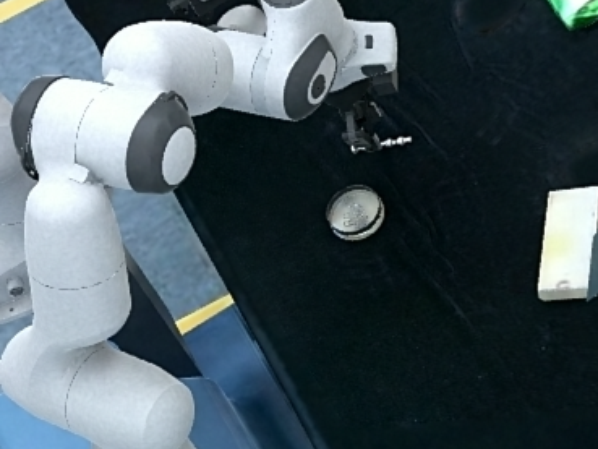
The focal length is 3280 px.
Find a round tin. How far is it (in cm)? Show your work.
Location: (367, 196)
Endpoints: (330, 224), (380, 199)
Size in the image = √((380 - 330)² + (224 - 199)²) = 56 px
Real size ≈ 7.4 cm
Distance = focal length · real size / size in the image = 3280 · 7.4 / 56 = 433.4 cm
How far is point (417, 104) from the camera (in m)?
4.386
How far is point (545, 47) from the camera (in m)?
4.384
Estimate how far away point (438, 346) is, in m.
4.181
